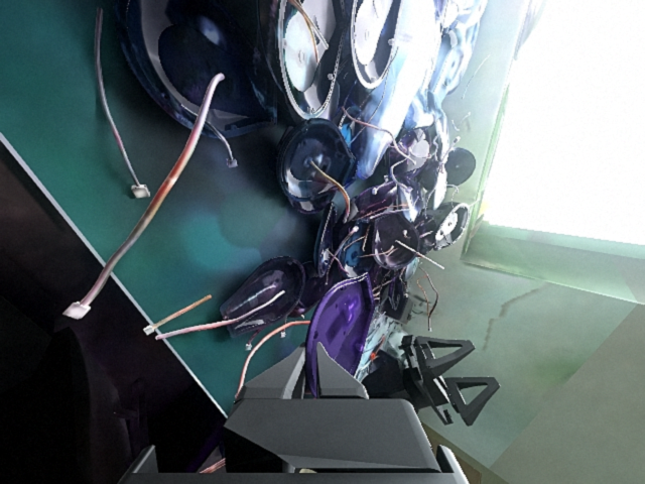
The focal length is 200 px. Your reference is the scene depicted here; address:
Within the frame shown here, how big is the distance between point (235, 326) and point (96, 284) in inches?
5.60

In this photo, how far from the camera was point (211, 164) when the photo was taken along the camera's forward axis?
0.610 feet

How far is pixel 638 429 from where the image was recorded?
21.94 inches

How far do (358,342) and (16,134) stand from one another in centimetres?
28.0

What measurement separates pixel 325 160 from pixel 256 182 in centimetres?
9.3

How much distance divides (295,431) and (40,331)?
73.5 centimetres

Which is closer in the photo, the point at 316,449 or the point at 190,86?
the point at 316,449

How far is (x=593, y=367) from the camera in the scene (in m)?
0.558

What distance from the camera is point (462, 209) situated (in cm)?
43.8

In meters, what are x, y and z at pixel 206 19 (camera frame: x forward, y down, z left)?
(0.154, -0.171, 0.089)

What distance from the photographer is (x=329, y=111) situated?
0.820ft

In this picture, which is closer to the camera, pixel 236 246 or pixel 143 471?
pixel 143 471

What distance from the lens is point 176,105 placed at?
0.151 meters

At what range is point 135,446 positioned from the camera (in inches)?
24.13

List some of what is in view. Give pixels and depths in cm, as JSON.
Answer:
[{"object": "dark oval shell", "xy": [387, 227], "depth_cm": 39.4}, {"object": "purple plastic shell", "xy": [341, 316], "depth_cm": 19.8}]

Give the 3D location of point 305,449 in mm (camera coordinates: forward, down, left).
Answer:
(65, 67, 5)

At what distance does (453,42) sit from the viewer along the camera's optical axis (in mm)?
365

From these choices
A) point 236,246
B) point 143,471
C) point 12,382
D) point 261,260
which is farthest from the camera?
point 12,382
